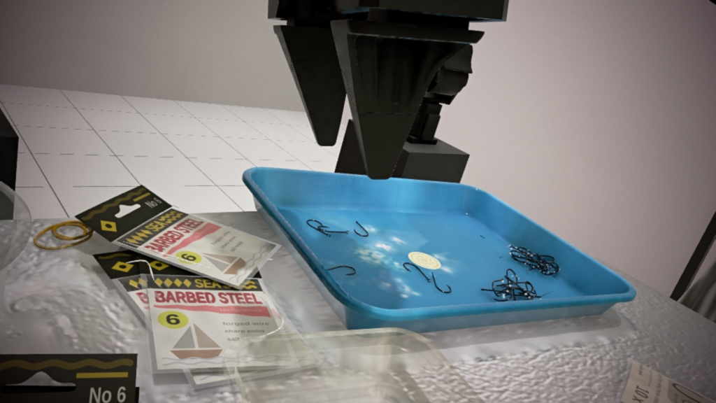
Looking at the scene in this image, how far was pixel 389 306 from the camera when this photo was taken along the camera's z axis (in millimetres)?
372

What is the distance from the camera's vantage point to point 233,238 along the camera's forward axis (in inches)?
14.70

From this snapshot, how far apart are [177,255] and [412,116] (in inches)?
6.64

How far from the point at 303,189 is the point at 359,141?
23.4cm

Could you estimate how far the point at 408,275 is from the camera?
0.42 metres

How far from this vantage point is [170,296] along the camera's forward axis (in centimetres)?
30.3

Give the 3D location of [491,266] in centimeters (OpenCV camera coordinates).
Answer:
(11.4, 5.5, 48.1)

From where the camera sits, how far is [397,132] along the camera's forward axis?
258 mm

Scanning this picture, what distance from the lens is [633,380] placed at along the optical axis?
0.36 m

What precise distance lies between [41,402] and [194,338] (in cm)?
7.3

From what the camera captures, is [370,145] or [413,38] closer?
[413,38]

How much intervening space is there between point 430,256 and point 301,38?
214 millimetres

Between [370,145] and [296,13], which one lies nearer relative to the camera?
[370,145]

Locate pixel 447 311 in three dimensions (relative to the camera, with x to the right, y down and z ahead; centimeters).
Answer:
(5.2, 6.4, 33.0)

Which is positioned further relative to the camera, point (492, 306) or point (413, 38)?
point (492, 306)

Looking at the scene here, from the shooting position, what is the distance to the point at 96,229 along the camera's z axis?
1.083 feet

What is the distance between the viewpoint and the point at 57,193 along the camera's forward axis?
2.00 meters

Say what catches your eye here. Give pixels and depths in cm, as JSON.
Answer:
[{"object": "rubber band", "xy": [64, 237], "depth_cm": 33.7}]
